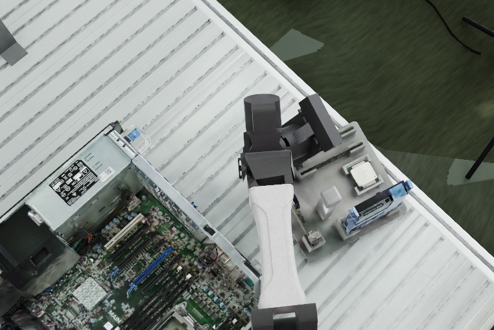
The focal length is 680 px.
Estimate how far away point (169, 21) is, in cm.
137.9
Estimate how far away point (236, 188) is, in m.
1.301
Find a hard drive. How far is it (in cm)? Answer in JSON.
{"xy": [371, 208], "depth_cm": 116.7}
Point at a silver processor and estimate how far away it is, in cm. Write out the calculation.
Pixel: (365, 173)
Edges: (356, 163), (369, 186)
Size in pixels = √((369 − 356)² + (186 − 163)²) = 26 px
True size ≈ 5.2 cm
Distance = focal length × true size ÷ size in pixels = 680 × 5.2 ÷ 26 = 136.0 cm
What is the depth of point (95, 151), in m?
1.118
